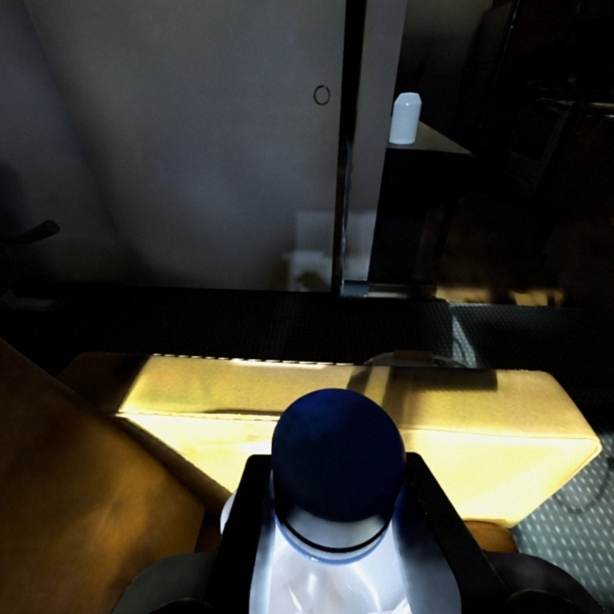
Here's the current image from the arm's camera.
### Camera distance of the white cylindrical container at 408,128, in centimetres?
Close to 143.9 cm.

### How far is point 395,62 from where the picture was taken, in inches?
Around 43.5 in.

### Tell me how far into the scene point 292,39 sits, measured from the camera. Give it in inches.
About 43.6 in.

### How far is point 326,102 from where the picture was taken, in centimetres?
Its depth is about 121.5 cm.

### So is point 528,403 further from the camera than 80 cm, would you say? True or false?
false

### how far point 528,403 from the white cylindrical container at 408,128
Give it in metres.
roughly 1.453 m

